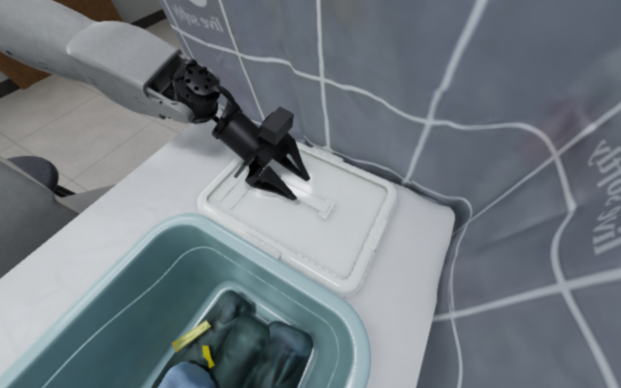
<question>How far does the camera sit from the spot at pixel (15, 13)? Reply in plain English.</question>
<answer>Around 30.3 cm.</answer>
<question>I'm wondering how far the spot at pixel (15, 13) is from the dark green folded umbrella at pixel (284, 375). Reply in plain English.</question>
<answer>Around 57.5 cm.</answer>
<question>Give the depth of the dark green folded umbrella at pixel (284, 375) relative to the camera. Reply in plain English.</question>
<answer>It's 25.8 cm away.</answer>
